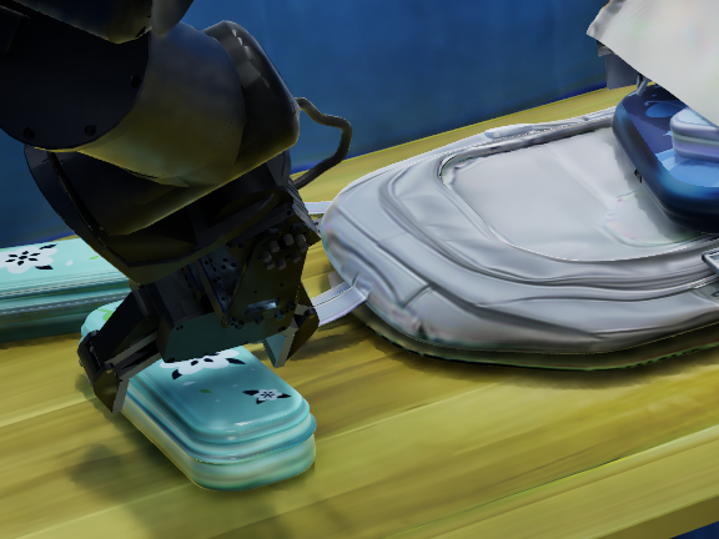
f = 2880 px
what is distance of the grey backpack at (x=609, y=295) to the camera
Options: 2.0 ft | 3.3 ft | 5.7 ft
5.7 ft
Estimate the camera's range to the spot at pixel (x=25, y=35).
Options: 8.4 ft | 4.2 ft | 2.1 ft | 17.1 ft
4.2 ft
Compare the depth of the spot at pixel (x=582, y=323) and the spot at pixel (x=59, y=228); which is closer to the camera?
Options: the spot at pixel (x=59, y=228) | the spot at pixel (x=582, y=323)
the spot at pixel (x=582, y=323)
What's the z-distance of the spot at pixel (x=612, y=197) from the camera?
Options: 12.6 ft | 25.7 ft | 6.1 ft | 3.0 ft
6.1 ft
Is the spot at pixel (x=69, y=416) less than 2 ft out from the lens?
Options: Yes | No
No
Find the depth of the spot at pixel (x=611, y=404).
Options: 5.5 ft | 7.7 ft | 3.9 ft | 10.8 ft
5.5 ft
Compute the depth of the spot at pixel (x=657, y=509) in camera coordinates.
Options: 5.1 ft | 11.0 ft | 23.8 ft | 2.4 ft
5.1 ft
